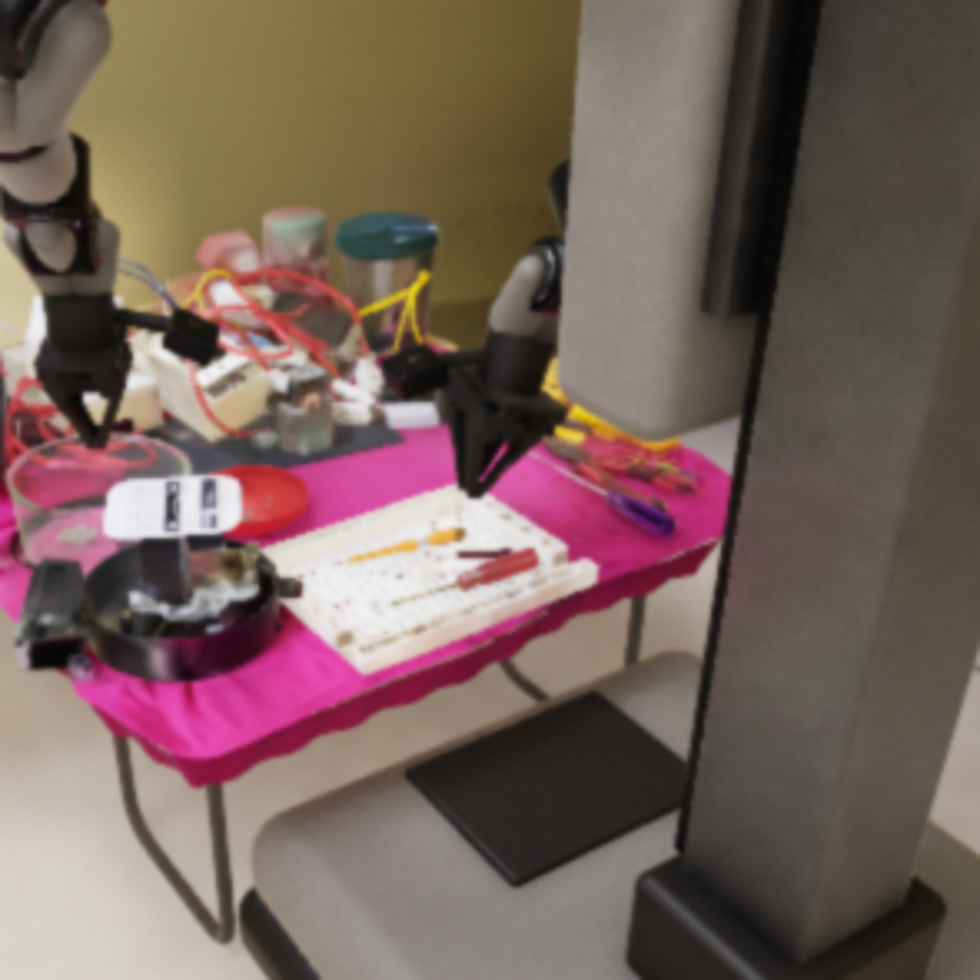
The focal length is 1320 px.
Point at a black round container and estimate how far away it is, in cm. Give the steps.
Location: (157, 592)
Endpoints: (30, 578), (278, 578)
Apparent span = 278 − 30 = 248 px
Actual span ≈ 20.3 cm
Depth = focal length × actual span / apparent span = 1320 × 20.3 / 248 = 108.0 cm
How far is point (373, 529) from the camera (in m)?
1.160
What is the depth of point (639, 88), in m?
0.633
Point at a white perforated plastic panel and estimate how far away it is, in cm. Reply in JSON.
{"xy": [396, 526], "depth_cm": 117.4}
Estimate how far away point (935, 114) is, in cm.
54.1
